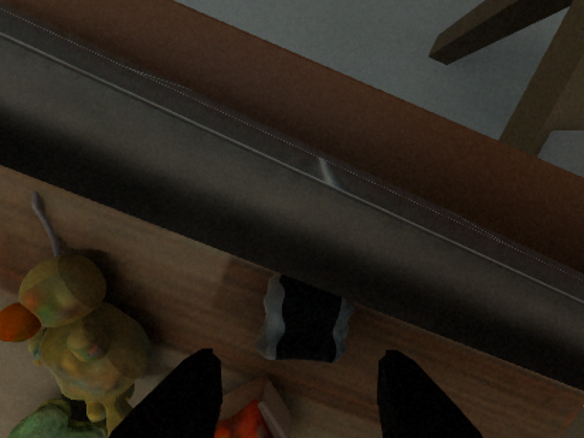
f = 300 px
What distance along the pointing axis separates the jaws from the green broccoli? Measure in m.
0.028
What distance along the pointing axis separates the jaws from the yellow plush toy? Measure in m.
0.022
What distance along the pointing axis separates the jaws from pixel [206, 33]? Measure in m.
0.049
